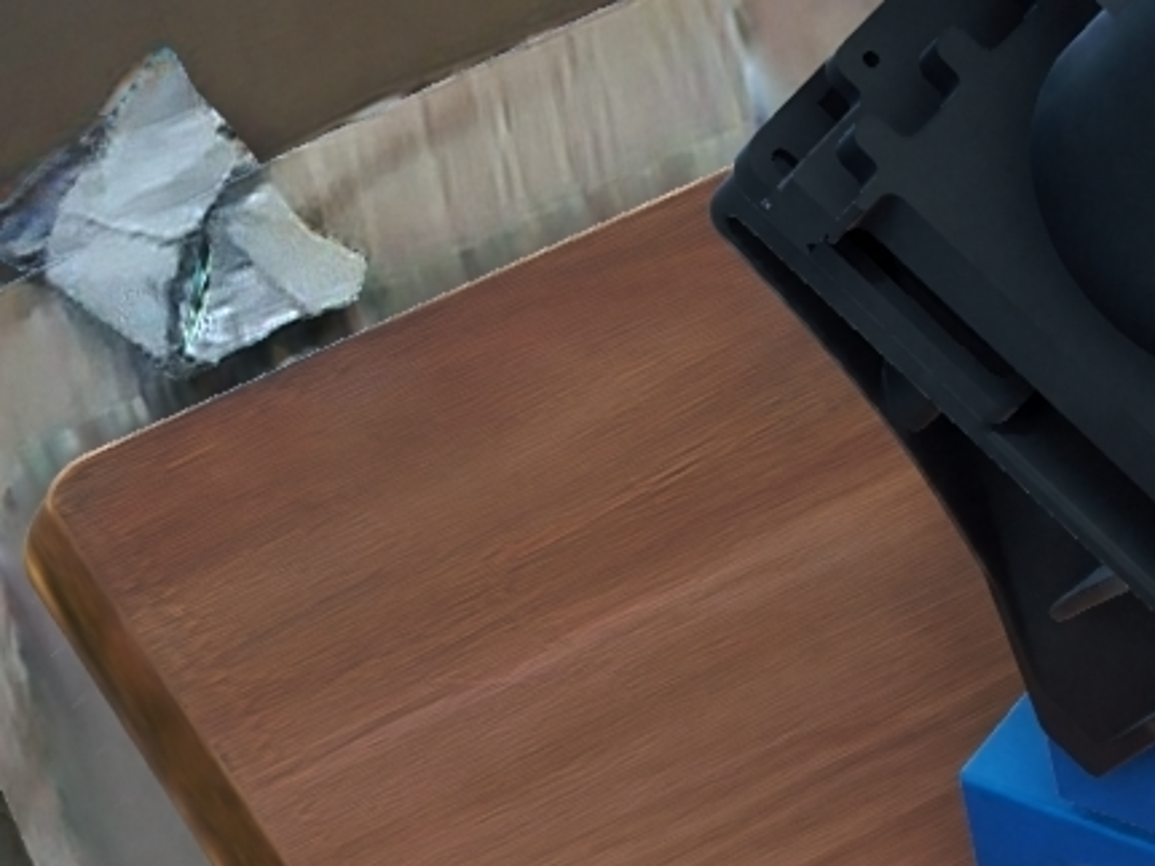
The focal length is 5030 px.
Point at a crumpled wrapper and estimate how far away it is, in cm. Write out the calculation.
Location: (87, 205)
Edges: (77, 145), (264, 337)
Apparent size = √((264 - 77)² + (337 - 145)²) = 268 px
Real size ≈ 4.9 cm
Distance from the camera = focal length · real size / apparent size = 5030 · 4.9 / 268 = 92.0 cm
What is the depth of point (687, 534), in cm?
87.1
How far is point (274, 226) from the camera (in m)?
0.92
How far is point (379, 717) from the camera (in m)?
0.85
